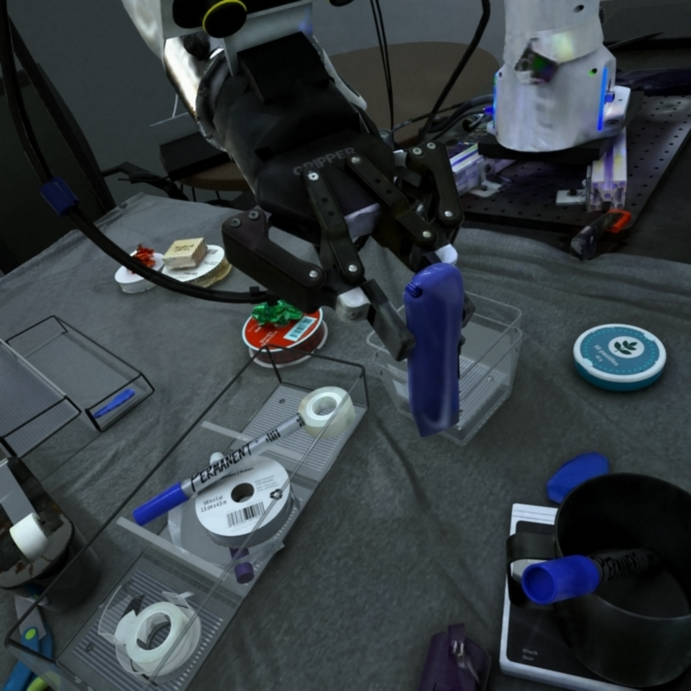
farther one between the white tape roll near (x=137, y=639) and the spot at (x=513, y=662): the white tape roll near (x=137, y=639)
the clear divided tray near (x=80, y=386) depth: 68 centimetres
the teal round tin near (x=595, y=352) distance from viewpoint: 52 centimetres
